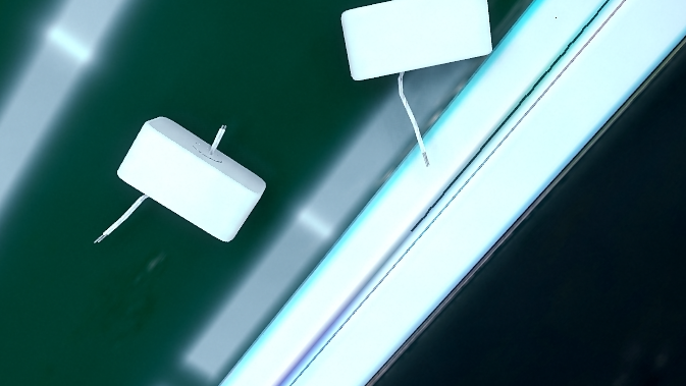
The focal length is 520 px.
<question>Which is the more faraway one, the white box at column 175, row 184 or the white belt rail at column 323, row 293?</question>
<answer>white belt rail</answer>
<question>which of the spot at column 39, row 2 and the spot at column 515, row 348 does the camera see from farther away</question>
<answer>spot at column 515, row 348</answer>
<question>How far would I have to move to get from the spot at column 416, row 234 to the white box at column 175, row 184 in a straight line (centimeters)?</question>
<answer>7.8</answer>
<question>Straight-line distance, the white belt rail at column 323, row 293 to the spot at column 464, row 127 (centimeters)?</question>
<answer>7.2</answer>
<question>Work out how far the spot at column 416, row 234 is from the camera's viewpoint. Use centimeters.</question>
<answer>17.5</answer>
